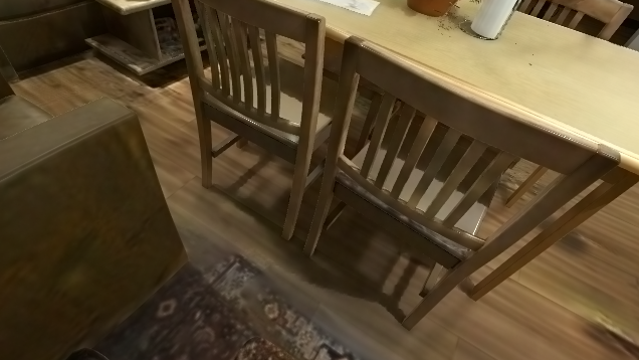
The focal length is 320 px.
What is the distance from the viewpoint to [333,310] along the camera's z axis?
43.04 inches

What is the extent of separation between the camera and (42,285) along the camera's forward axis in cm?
63.0

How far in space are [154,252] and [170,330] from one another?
258 millimetres

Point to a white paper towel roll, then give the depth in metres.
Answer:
(493,5), 0.956 metres

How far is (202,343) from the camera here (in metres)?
0.95

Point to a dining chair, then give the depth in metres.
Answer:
(272,101), 0.878 metres

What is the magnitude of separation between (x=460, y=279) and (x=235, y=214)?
859 mm

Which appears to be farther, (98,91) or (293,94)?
(98,91)

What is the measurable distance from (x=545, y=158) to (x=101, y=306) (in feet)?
3.49

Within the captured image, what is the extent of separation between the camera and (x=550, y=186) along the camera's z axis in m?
0.57

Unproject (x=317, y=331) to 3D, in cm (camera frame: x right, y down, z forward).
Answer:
(-1.4, 50.7, 103.5)

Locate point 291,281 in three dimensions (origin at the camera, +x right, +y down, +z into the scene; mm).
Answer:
(-111, 373, 1140)

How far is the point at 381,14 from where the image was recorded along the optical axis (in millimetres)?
1022

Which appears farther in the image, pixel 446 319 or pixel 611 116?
pixel 446 319

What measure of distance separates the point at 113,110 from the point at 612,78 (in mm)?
1291

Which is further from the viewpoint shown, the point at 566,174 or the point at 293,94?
the point at 293,94

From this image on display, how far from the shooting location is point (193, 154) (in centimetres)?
149.0

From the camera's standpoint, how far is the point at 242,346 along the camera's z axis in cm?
94.7

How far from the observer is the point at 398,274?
1.24 meters
